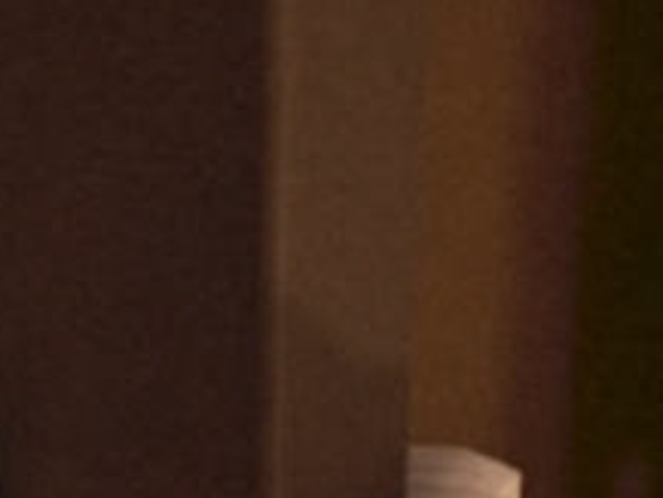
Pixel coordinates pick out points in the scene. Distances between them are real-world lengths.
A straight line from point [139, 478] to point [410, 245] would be 1.4 inches long.
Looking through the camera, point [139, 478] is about 6.7 inches away.
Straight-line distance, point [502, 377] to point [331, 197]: 9.0 inches.
